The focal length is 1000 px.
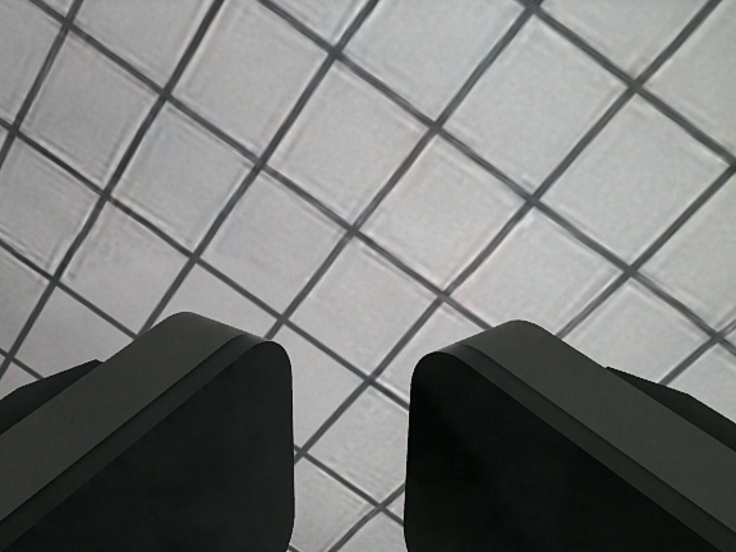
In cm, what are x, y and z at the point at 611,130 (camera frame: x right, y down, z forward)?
(7.3, -4.3, 30.3)

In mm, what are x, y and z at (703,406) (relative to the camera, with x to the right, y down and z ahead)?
(21, 8, 64)

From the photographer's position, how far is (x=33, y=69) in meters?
0.333

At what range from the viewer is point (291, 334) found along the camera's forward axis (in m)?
0.365

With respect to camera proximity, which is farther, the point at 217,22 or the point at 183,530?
the point at 217,22

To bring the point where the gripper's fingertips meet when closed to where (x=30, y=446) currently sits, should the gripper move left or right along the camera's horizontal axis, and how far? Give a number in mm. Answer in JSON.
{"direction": "left", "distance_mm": 16}

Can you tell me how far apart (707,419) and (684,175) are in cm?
25.6

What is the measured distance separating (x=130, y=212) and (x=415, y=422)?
11.84 inches

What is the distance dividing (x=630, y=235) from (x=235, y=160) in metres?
0.130

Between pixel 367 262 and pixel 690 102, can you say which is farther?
pixel 367 262

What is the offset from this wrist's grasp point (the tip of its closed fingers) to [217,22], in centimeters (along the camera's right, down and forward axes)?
(-4.5, -8.8, 23.5)

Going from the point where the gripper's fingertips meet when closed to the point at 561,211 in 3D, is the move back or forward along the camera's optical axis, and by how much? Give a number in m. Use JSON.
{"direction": "forward", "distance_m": 0.242}

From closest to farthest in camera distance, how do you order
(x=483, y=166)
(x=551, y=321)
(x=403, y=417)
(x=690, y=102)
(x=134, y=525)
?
(x=134, y=525) < (x=690, y=102) < (x=483, y=166) < (x=551, y=321) < (x=403, y=417)

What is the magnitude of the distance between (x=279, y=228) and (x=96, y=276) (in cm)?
7.8

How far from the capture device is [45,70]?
333 millimetres

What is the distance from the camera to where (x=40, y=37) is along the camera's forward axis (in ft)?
1.072

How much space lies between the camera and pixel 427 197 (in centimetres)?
32.6

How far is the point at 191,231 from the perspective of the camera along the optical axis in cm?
35.2

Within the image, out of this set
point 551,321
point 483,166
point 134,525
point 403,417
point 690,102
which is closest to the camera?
point 134,525

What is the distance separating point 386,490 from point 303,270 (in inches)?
3.94

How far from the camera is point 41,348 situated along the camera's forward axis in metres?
0.394

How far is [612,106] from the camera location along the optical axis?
0.299m

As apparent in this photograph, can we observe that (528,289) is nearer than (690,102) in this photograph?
No

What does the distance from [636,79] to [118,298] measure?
0.658 ft

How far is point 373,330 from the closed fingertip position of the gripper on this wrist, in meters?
0.280

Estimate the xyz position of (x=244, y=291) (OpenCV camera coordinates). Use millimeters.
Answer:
(-44, 6, 360)

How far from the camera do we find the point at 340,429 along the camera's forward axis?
382mm
